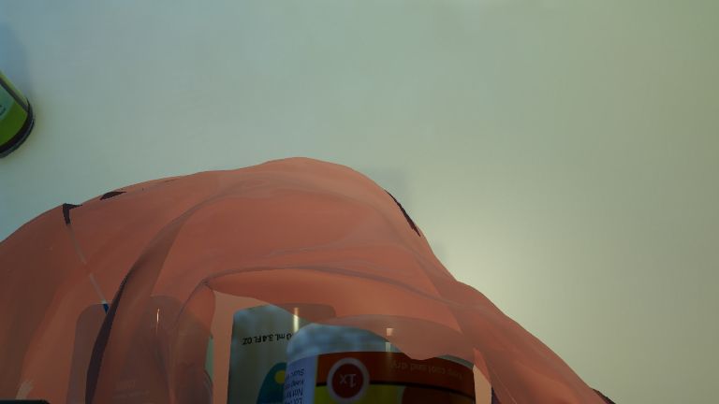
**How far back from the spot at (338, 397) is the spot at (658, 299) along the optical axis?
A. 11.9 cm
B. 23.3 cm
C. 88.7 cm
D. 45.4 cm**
A.

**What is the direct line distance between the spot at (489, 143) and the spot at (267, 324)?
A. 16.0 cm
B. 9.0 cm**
A.

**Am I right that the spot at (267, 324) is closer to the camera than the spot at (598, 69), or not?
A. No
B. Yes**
B.

